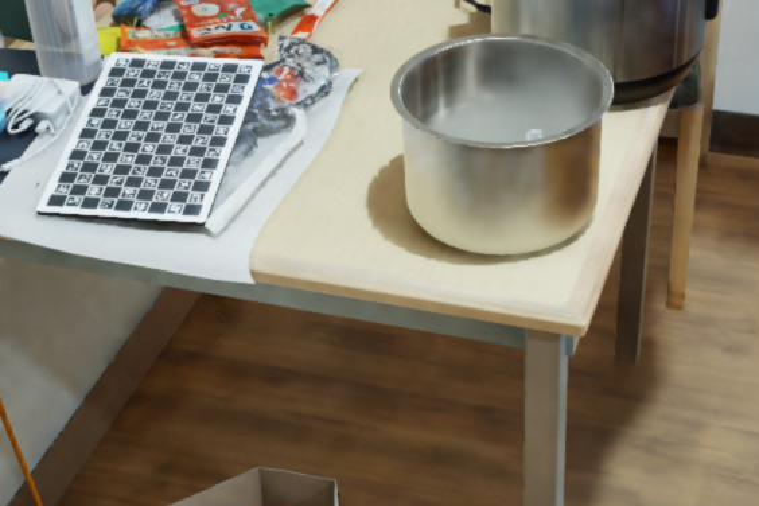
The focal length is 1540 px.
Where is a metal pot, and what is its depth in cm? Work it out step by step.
Location: (466, 123)
Edges: (403, 143), (599, 143)
Size in pixels = 599 - 403 = 196 px
Real size ≈ 21.1 cm
Depth = focal length × real size / size in pixels = 1540 × 21.1 / 196 = 165.8 cm
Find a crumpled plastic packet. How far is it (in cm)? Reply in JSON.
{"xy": [306, 61], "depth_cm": 194.6}
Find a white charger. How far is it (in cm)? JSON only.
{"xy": [34, 96], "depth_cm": 189.6}
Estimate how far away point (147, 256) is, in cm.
171.3
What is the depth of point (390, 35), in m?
2.089
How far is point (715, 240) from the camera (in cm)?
299.8
